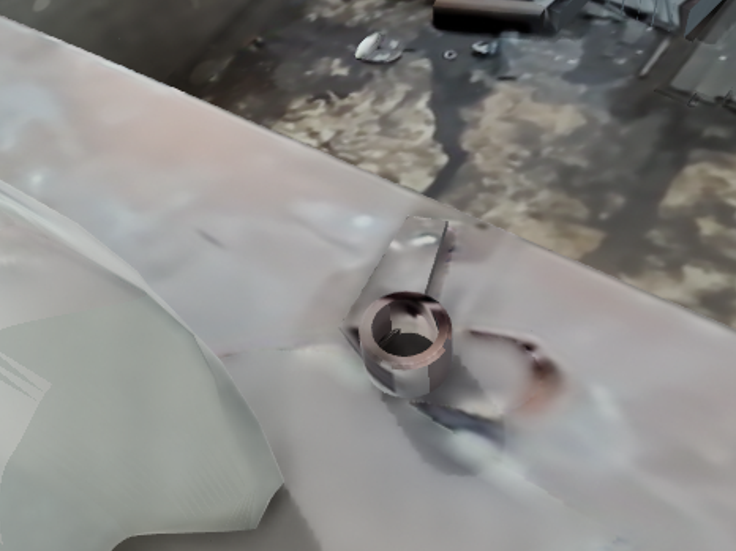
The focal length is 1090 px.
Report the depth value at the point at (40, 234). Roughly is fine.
That's 13 inches.
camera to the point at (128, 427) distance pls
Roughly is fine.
About 14 inches from the camera.
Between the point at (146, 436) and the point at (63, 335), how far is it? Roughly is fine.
It's about 2 inches.
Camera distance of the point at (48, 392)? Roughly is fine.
Around 13 inches.
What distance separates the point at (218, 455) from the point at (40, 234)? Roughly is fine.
My estimate is 4 inches.
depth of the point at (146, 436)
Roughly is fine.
Roughly 14 inches.
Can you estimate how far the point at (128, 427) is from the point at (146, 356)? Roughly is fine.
Estimated: 1 inch.
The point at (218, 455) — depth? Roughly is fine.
Its depth is about 15 inches.
